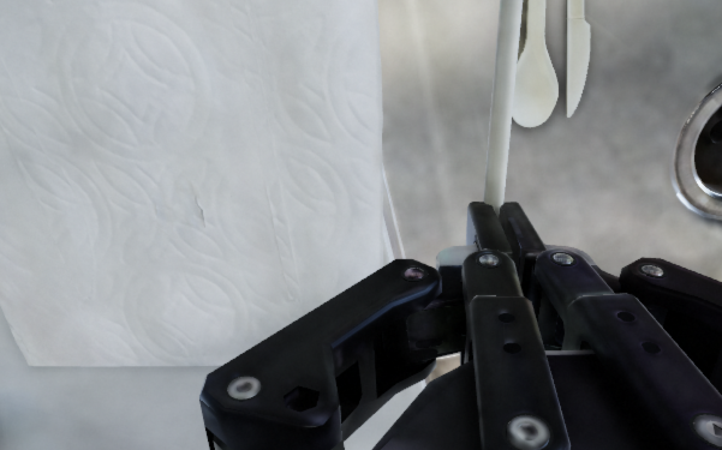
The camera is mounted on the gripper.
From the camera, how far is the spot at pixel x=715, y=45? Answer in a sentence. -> The z-distance from the camera to the spot at pixel x=715, y=45 is 0.360 m.
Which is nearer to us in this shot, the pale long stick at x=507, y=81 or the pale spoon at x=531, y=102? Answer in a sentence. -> Comparing the pale long stick at x=507, y=81 and the pale spoon at x=531, y=102, the smaller distance from the camera belongs to the pale long stick.
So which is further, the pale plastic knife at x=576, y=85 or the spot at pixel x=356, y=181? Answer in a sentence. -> For the pale plastic knife at x=576, y=85 versus the spot at pixel x=356, y=181, the deeper object is the pale plastic knife at x=576, y=85.
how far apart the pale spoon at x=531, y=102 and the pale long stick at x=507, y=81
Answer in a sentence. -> The segment joining the pale spoon at x=531, y=102 and the pale long stick at x=507, y=81 has a length of 0.250 m.
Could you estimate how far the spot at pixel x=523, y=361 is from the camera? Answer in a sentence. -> The camera is separated from the spot at pixel x=523, y=361 by 0.081 m.
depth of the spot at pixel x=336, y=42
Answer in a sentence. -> Judging by eye, the spot at pixel x=336, y=42 is 0.199 m from the camera.
